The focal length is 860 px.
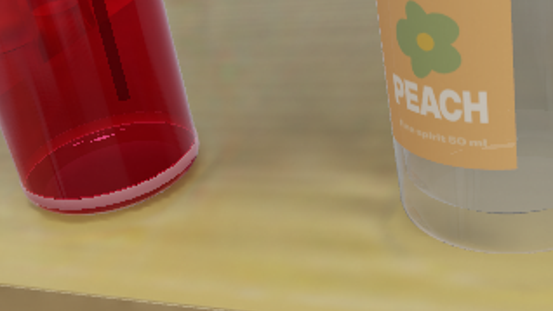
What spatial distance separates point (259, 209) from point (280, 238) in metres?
0.013

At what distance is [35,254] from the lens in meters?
0.170

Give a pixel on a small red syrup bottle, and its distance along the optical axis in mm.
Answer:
[103,40], 163 mm

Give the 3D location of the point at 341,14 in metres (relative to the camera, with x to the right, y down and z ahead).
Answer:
(0.019, -0.042, 0.263)

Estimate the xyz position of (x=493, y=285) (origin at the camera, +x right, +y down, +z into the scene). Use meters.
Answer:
(0.034, 0.021, 0.137)

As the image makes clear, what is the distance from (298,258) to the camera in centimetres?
15.3

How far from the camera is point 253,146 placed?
0.195 m

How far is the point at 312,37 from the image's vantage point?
251 mm

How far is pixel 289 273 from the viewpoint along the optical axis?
0.149 metres

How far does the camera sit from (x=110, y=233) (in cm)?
17.2

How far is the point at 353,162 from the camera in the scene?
180mm

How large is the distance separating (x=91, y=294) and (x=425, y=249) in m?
0.060

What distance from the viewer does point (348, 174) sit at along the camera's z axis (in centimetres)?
17.6
